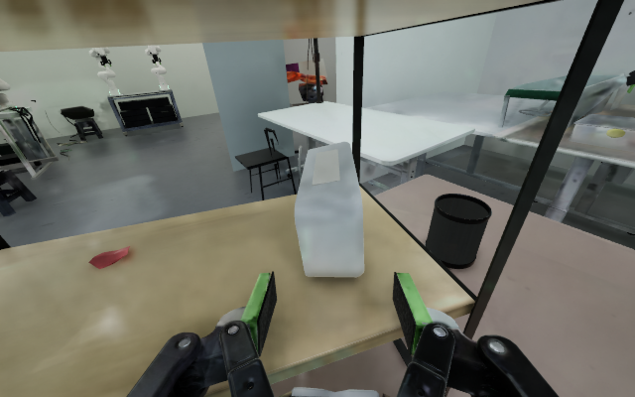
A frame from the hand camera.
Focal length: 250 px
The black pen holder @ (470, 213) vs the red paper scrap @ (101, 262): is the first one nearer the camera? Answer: nope
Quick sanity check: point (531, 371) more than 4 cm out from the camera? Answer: yep
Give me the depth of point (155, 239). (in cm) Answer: ~25 cm
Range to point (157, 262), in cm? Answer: ~22 cm
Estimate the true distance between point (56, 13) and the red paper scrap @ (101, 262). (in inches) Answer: ~9 in
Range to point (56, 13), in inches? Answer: ~3 in
